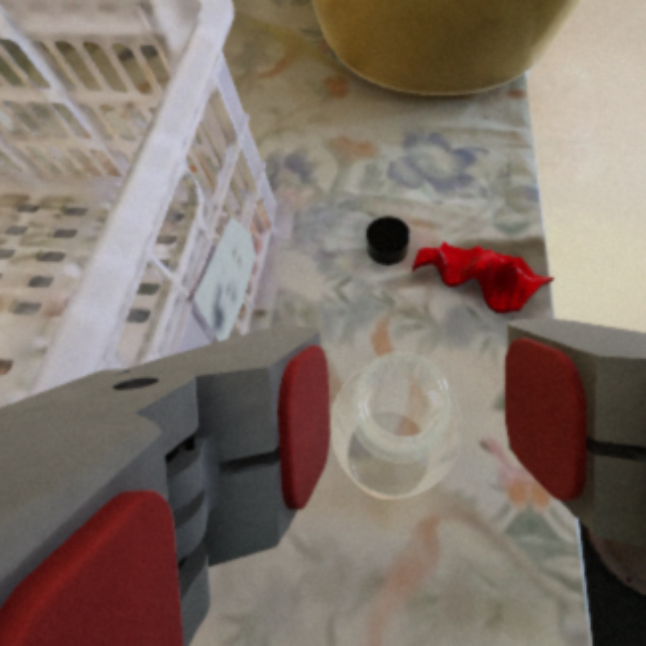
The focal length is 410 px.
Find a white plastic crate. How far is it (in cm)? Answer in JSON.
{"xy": [92, 292], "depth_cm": 14.0}
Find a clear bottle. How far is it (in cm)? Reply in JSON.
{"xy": [391, 425], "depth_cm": 28.2}
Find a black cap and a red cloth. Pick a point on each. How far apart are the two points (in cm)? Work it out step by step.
Black cap: pixel (383, 238), depth ≈ 32.7 cm
Red cloth: pixel (508, 294), depth ≈ 31.0 cm
Difference across the image ≈ 10.3 cm
Depth difference = 32.7 - 31.0 = 1.7 cm
Straight-line distance = sqrt(difference across the image^2 + depth difference^2) = sqrt(10.3^2 + 1.7^2) = 10.4 cm
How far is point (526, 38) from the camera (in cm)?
36.8
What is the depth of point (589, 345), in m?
0.08
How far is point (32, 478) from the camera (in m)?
0.03
